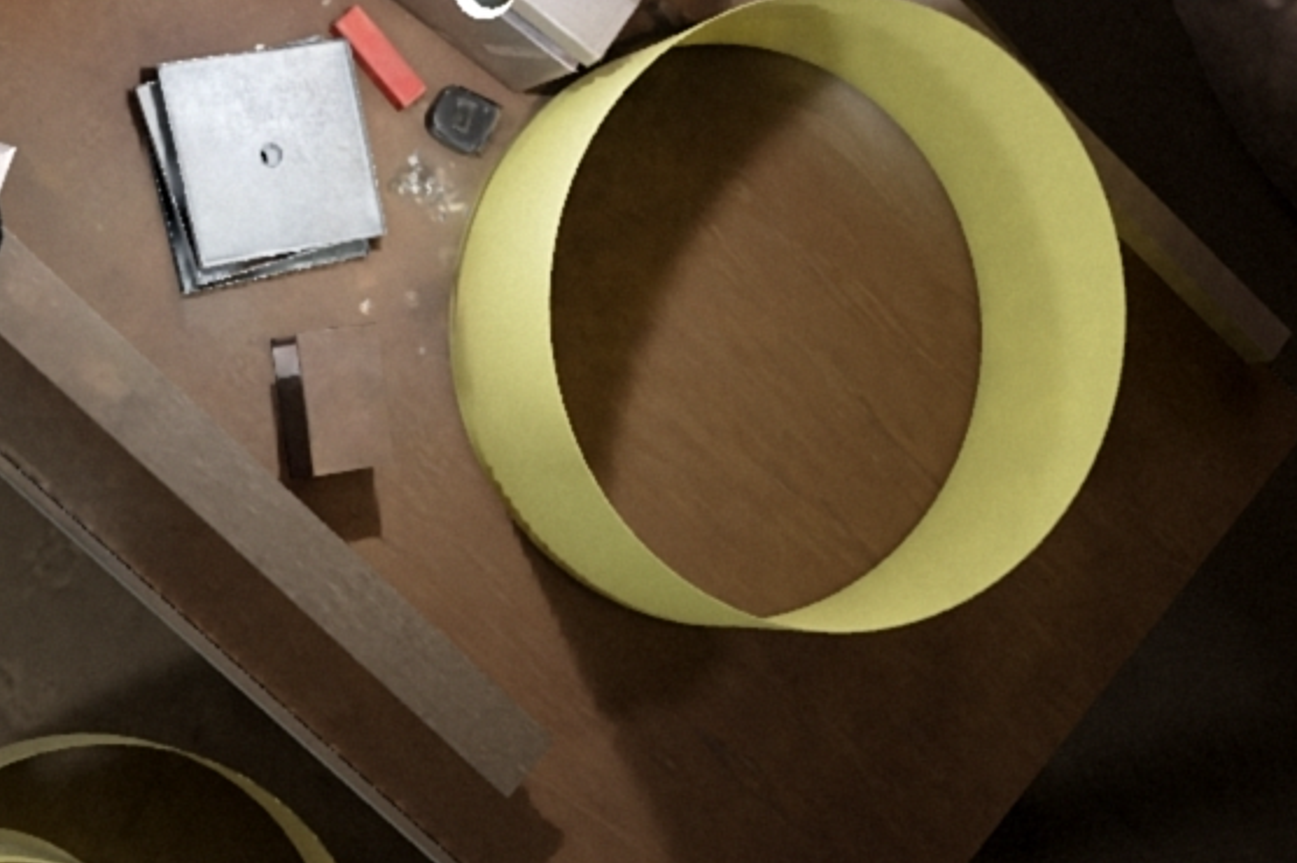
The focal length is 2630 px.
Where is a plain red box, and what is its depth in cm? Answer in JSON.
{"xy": [379, 61], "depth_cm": 309.8}
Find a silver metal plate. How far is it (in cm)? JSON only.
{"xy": [222, 169], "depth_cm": 305.3}
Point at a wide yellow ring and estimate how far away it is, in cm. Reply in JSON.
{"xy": [1043, 425], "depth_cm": 327.4}
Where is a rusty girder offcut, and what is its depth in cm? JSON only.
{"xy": [346, 432], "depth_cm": 305.9}
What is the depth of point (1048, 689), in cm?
352.5
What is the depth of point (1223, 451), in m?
3.58
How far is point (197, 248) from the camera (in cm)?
304.5
